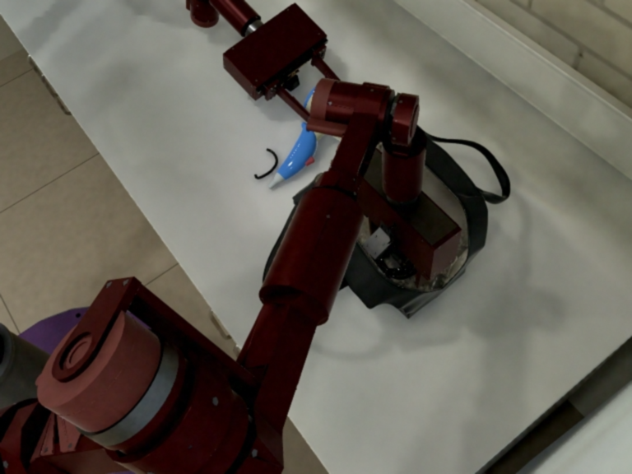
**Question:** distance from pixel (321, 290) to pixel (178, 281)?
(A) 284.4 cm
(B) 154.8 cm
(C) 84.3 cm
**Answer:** (B)

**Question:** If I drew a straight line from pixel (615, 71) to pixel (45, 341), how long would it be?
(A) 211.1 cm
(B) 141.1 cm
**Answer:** (B)

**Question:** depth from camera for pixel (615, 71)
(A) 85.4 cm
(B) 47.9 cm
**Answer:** (A)

